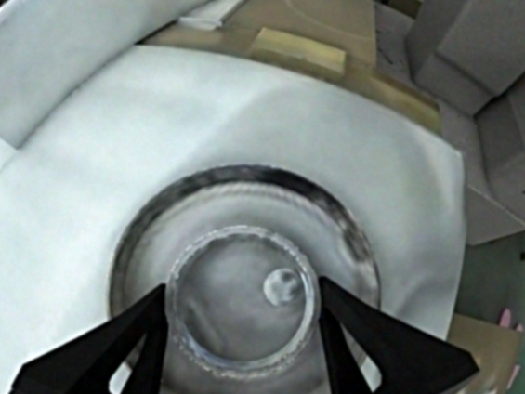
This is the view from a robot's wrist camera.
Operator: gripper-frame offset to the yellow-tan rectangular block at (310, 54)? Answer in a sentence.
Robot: Reaching the yellow-tan rectangular block at (310, 54) means the fingers travel 6 centimetres to the right, 12 centimetres up and 12 centimetres forward.
